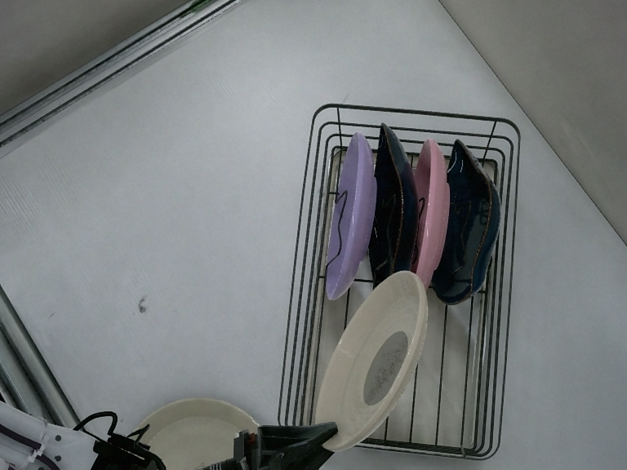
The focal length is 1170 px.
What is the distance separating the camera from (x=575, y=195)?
1509mm

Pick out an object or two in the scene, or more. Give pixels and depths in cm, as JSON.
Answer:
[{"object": "cream plate", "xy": [353, 382], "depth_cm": 125.4}]

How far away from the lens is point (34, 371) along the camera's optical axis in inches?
59.00

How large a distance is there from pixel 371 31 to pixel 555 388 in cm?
53.9

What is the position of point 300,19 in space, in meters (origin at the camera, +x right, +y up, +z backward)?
(-0.019, 0.297, -1.603)

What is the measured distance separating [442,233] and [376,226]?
168 mm

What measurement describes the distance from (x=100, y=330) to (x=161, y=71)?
365 millimetres

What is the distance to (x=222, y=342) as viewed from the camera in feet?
4.87

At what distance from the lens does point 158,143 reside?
156.4 cm

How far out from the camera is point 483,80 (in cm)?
156.1

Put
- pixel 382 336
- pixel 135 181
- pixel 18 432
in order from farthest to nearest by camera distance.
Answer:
pixel 135 181, pixel 382 336, pixel 18 432

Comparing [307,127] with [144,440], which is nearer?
[144,440]

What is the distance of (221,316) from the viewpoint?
149.3 cm

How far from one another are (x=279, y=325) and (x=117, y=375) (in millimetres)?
215

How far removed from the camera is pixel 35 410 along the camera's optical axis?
1485 mm

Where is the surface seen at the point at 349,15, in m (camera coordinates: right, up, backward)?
(0.049, 0.301, -1.599)

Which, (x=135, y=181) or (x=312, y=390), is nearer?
(x=312, y=390)

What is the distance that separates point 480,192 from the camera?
4.635 ft
